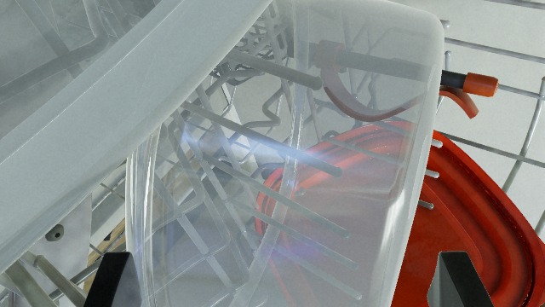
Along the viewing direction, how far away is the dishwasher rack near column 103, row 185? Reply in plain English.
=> Somewhere near 51.7 cm.
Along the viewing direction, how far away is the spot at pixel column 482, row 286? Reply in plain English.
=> Somewhere near 11.2 cm.
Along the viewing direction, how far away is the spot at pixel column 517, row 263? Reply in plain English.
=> Somewhere near 28.1 cm.
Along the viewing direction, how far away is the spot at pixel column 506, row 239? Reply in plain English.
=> Somewhere near 29.1 cm.
